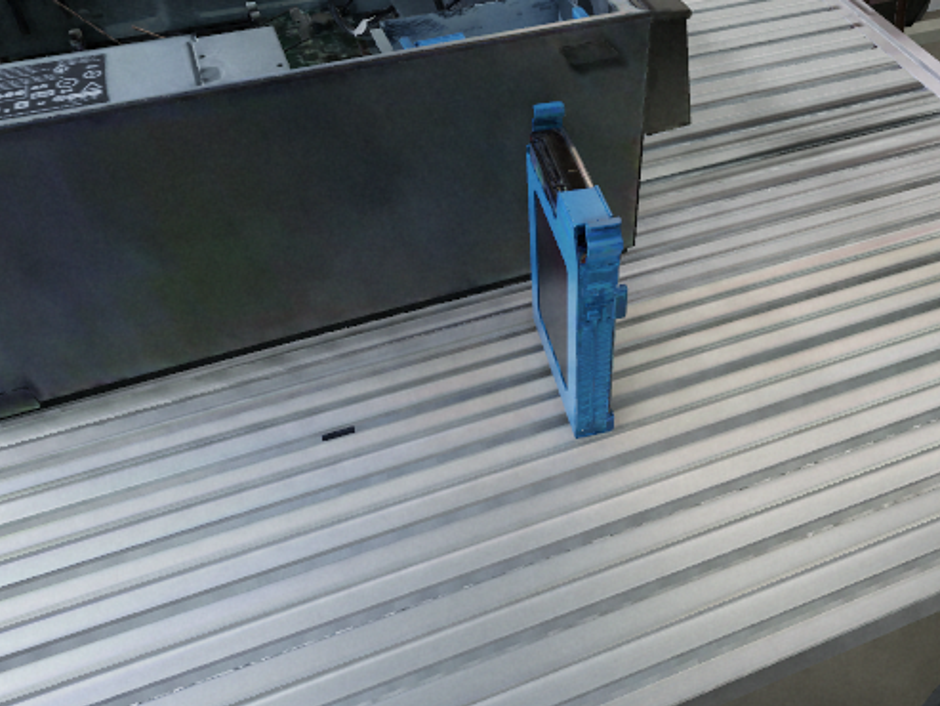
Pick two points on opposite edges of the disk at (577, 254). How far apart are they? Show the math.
Physical span ≈ 16.5 cm
Opposite edges: (573, 143), (584, 436)
Apparent span = √((584 - 573)² + (436 - 143)²) = 293 px
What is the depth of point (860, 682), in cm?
124.8
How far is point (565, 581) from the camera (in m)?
0.441
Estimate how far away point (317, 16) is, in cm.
75.9
